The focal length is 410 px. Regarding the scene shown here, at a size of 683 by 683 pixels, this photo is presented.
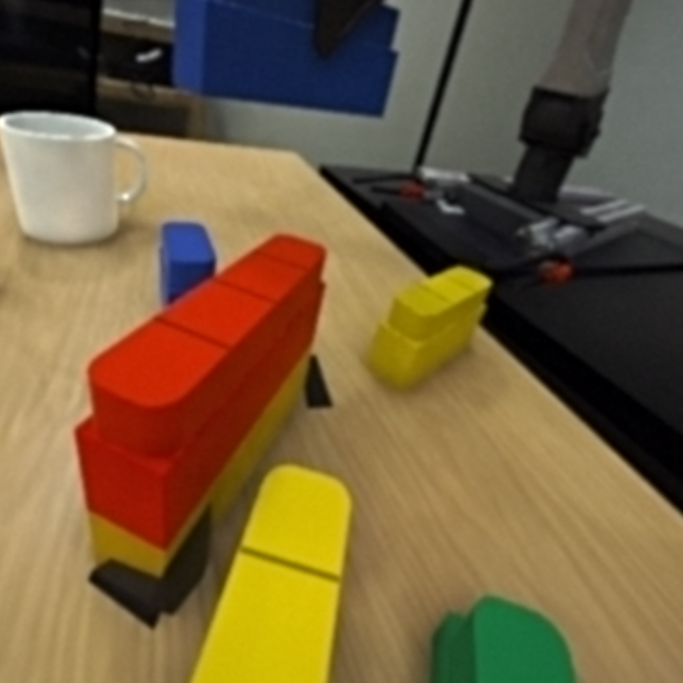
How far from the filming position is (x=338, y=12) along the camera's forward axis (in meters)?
0.19

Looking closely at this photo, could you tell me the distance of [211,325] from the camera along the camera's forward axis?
131 millimetres

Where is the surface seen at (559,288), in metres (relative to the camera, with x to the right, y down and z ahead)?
(0.248, -0.065, 0.486)

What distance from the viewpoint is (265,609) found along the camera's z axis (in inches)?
4.33

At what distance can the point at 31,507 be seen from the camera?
16.9 centimetres

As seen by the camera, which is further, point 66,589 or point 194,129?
point 194,129

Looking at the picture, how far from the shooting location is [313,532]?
0.419 feet

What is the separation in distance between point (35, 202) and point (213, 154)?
0.40 meters

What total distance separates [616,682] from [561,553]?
0.149 ft

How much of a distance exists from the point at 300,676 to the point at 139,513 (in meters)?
0.06

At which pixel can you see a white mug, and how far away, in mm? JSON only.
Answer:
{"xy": [83, 175], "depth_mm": 300}

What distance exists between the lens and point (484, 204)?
561 mm

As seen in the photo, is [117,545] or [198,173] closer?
[117,545]

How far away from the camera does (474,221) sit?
1.900 ft

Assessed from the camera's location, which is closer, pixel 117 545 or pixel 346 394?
pixel 117 545

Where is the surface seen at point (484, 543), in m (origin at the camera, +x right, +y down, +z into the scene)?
(0.064, 0.090, 0.205)

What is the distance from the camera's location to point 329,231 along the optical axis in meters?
0.47

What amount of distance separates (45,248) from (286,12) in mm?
268

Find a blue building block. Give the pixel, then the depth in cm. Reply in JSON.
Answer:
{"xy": [273, 54], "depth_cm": 18.3}

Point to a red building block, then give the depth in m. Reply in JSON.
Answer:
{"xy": [221, 371], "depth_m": 0.123}
